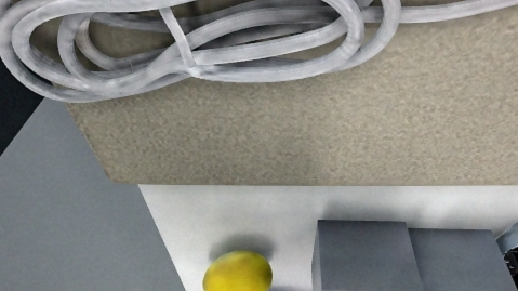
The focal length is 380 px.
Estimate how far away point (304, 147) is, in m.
0.261
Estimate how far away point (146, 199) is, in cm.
36.8
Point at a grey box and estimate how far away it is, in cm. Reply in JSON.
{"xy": [352, 275], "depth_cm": 34.1}
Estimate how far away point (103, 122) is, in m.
0.249
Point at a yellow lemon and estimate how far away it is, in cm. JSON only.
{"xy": [237, 270], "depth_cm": 38.9}
